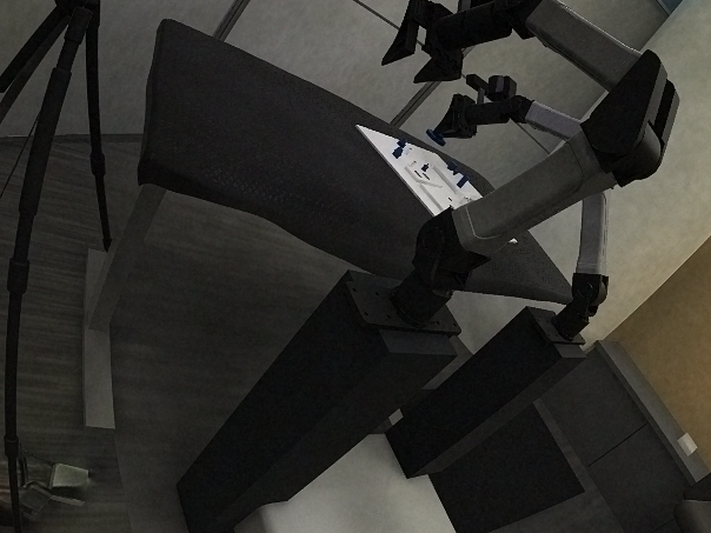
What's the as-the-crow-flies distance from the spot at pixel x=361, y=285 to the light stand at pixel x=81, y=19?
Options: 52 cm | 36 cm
52 cm
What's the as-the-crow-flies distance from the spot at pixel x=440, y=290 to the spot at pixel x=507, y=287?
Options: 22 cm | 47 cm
47 cm
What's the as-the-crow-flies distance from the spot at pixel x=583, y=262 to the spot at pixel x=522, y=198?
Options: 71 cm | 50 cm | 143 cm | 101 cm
50 cm
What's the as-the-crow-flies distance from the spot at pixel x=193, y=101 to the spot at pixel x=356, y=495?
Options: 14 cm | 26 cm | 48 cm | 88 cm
88 cm
